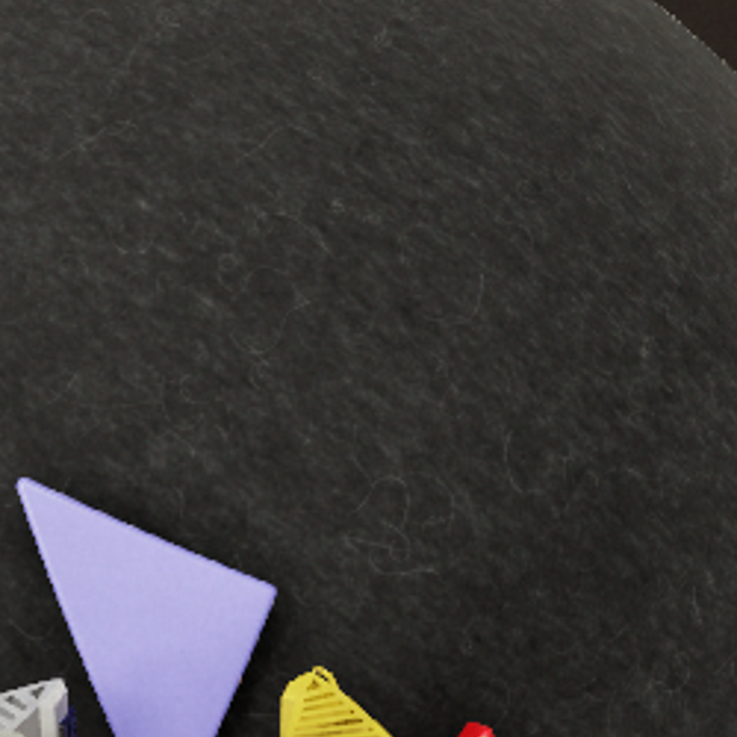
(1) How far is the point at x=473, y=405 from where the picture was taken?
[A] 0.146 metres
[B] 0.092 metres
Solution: A
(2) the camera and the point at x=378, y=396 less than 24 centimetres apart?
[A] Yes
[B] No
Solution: A
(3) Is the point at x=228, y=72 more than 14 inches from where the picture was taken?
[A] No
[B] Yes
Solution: A
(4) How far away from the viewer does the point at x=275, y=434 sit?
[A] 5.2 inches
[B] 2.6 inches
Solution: A
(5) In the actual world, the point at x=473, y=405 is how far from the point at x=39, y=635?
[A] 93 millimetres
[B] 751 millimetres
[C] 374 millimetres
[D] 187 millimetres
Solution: A
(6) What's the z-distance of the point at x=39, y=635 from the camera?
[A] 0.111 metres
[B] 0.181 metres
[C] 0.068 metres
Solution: A
